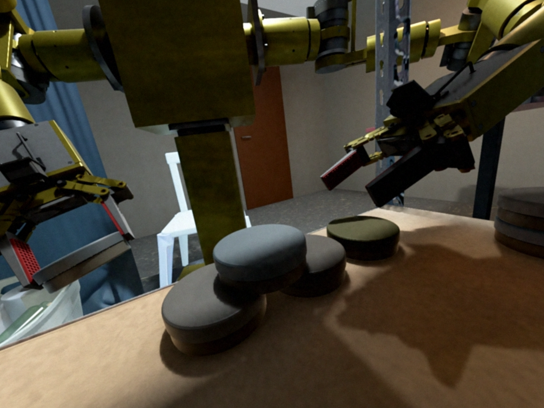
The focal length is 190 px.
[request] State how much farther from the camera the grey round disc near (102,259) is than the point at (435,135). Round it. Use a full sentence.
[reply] Behind the point at (435,135), at a greater camera distance, sits the grey round disc near (102,259), by 4 cm.
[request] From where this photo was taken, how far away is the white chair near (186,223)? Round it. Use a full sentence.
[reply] The range from the camera to the white chair near (186,223) is 106 cm.
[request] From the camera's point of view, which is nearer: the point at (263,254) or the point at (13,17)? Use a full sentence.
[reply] The nearer to the camera, of the point at (263,254) and the point at (13,17), is the point at (263,254).
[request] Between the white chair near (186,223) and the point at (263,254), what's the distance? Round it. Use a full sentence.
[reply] Taking depth into account, the white chair near (186,223) and the point at (263,254) are 103 cm apart.
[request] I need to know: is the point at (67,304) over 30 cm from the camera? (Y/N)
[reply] Y.
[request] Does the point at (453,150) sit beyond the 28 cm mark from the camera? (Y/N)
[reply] N.
